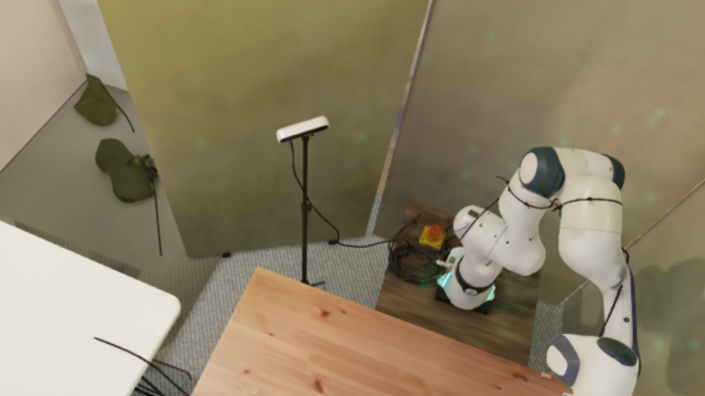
Pixel (231, 200) is how far from the camera (meters)? No need to be exact.
2.0
Pixel (610, 171) is how far from the camera (meters)? No need to be exact.
1.1
Pixel (397, 345) is how far from the camera (meters)? No need to be exact.
1.4
Pixel (492, 148) is how far from the camera (meters)? No need to be exact.
1.8
Pixel (330, 169) is how far from the camera (meters)? No need to be exact.
2.0
Pixel (386, 142) is how far from the camera (meters)? No need to be exact.
1.9
